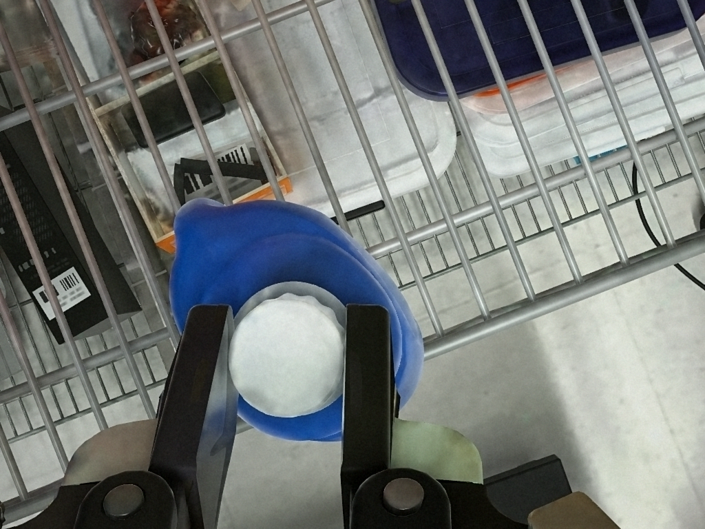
1. How far off is the spot at pixel column 283, row 355 from whoever took this picture?
Roughly 11.7 cm
2. How far from the camera would you say the spot at pixel column 482, row 447 is?
Roughly 102.5 cm
3. Estimate depth: the spot at pixel column 281, row 437.
Roughly 14.7 cm
4. Quick one: the spot at pixel column 427, row 393 or the spot at pixel column 356, row 128, which is farther out from the camera?
The spot at pixel column 427, row 393
5. Where along the depth axis is the spot at pixel column 586, row 462, counting from the camera?
Roughly 102.4 cm
6. For this image, determine the depth of the spot at pixel column 480, row 346.
Roughly 102.5 cm
7. For the log: distance between the spot at pixel column 482, row 447 and the spot at pixel column 480, row 346?
Roughly 14.1 cm
